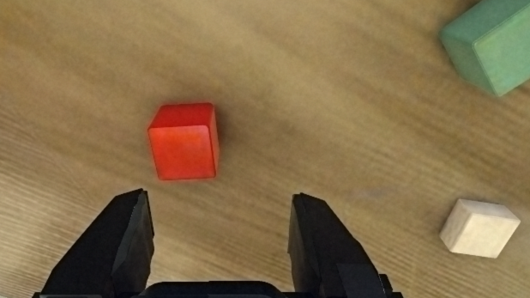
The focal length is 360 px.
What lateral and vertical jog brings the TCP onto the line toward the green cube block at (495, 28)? 10.9 cm right, 6.1 cm up
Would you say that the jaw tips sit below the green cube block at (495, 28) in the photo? Yes
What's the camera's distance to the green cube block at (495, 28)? 14.3 cm
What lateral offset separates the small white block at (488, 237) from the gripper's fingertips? 15.4 cm right
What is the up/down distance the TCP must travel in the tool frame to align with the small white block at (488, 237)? 6.0 cm down
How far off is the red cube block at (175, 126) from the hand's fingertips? 5.1 cm
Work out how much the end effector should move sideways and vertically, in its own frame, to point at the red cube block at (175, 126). 2.2 cm left, 1.7 cm up
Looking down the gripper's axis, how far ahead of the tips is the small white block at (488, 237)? 5.3 cm
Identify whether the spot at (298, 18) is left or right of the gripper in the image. Right
